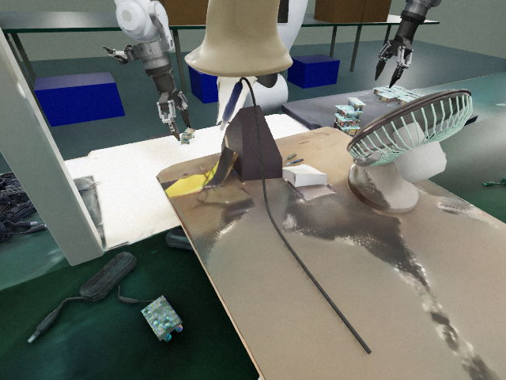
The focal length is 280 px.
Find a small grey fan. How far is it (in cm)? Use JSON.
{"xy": [390, 131], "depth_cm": 43.7}
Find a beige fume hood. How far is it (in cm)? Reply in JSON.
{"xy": [236, 42], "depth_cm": 42.3}
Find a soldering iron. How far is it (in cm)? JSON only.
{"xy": [234, 92], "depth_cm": 53.5}
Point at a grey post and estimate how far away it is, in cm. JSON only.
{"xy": [29, 160], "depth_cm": 35.9}
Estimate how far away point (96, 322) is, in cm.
39.8
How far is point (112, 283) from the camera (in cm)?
43.7
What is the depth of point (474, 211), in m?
0.509
